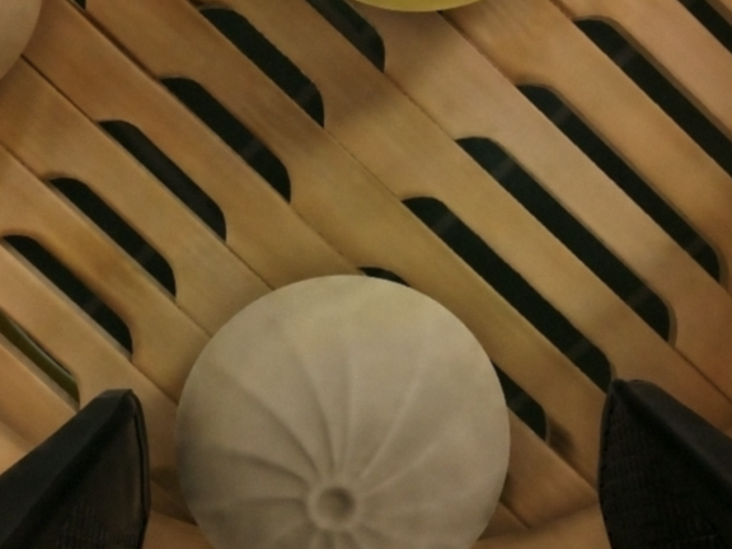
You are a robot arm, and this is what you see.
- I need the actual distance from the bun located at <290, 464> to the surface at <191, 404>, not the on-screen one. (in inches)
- 0.8 in or so.
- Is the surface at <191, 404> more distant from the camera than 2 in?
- Yes
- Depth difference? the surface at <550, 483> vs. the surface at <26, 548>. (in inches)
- Something like 2.8 in.
